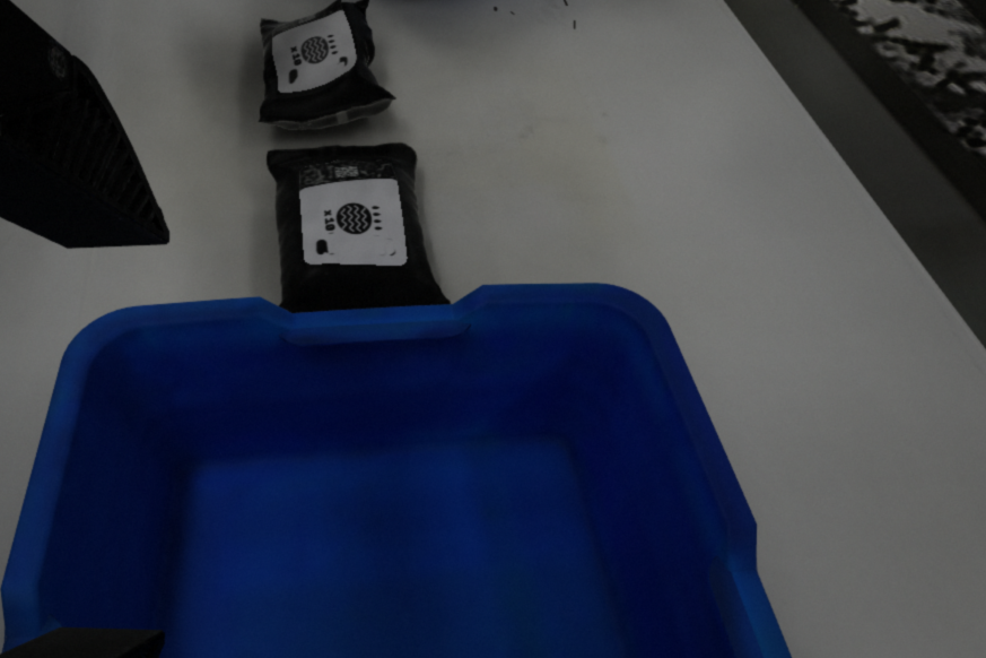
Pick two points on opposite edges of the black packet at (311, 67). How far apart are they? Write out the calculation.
Real span ≈ 7.8 cm
Endpoints: (264, 80), (374, 52)
Span in pixels = √((374 − 264)² + (80 − 52)²) = 114 px
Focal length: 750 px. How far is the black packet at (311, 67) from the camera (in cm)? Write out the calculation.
Distance = focal length × real span / span in pixels = 750 × 7.8 / 114 = 51.3 cm
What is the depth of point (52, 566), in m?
0.24
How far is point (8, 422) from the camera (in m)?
0.35
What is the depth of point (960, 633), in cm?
31.2
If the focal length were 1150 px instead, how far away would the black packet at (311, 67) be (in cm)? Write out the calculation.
Distance = focal length × real span / span in pixels = 1150 × 7.8 / 114 = 78.7 cm
